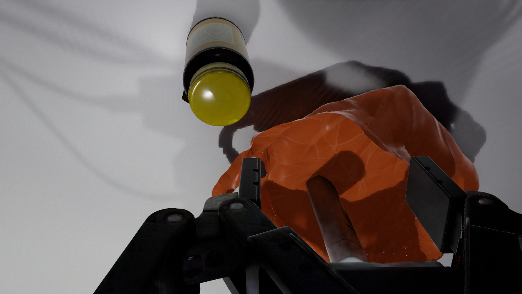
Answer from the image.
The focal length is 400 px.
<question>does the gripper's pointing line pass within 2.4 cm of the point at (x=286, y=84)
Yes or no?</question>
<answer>Yes.</answer>
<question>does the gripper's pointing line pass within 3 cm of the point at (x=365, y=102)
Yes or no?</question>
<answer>No.</answer>
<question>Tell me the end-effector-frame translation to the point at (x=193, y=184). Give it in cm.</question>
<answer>10.0 cm to the left, 11.9 cm down, 22.3 cm forward.</answer>
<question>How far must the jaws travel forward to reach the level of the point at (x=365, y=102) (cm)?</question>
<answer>19.7 cm.</answer>
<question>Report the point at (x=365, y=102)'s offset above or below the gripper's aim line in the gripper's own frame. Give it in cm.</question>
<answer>2.2 cm down.</answer>
